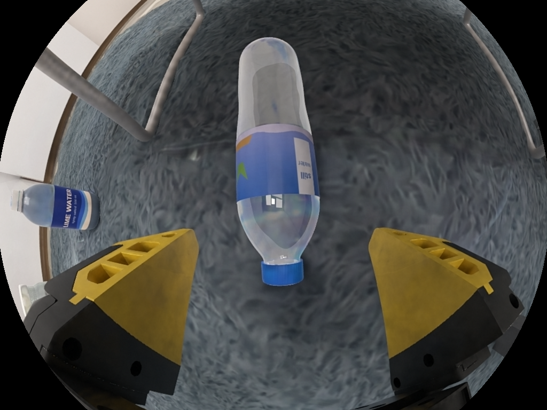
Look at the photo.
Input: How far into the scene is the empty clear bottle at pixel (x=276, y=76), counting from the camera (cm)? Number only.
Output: 12.1
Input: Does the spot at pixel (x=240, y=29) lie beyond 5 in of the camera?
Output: Yes
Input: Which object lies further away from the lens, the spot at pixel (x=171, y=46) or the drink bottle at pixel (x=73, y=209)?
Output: spot at pixel (x=171, y=46)
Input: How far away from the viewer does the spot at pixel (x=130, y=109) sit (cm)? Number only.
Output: 23.3
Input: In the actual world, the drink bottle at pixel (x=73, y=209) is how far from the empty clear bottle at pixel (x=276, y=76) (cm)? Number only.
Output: 33.3
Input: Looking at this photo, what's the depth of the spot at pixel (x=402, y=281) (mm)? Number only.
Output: 61
